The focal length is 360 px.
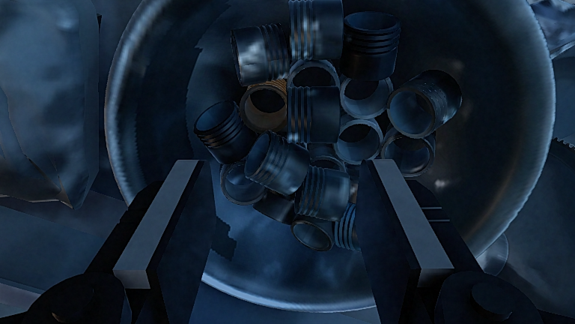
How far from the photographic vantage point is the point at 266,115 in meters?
0.218

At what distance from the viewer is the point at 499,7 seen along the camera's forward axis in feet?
0.434

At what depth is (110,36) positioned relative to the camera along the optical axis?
21.1 cm

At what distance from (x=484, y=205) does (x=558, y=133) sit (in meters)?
0.793

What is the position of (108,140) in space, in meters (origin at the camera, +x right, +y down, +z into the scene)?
(-0.081, -0.010, 0.162)

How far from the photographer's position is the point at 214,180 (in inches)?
8.97

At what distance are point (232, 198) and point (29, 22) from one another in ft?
0.407

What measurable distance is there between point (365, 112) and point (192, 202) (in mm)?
144

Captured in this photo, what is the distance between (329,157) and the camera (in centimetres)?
20.7

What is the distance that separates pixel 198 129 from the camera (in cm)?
20.2

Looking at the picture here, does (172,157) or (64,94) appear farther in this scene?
(172,157)

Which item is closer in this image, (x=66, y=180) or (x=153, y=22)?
(x=153, y=22)

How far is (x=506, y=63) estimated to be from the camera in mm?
147

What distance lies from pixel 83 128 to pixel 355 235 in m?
0.154

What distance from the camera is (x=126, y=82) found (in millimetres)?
150

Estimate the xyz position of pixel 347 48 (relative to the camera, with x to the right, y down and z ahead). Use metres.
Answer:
(0.029, -0.055, 0.173)

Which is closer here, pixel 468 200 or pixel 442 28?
pixel 442 28
